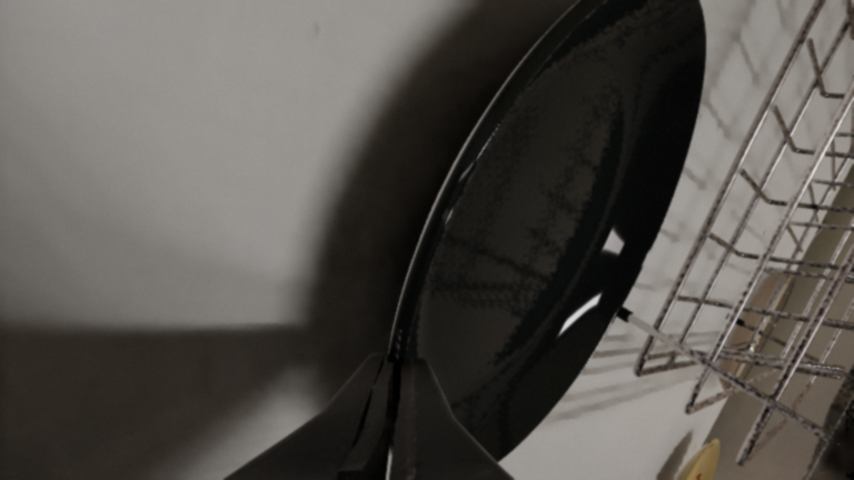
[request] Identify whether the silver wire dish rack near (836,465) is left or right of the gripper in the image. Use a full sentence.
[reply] Relative to the gripper, the silver wire dish rack near (836,465) is on the right.
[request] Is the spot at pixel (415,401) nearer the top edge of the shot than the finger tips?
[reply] No.
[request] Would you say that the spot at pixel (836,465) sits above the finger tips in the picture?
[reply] No.
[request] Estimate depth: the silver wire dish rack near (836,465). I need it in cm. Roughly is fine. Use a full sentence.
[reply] The scene depth at the silver wire dish rack near (836,465) is 25 cm.
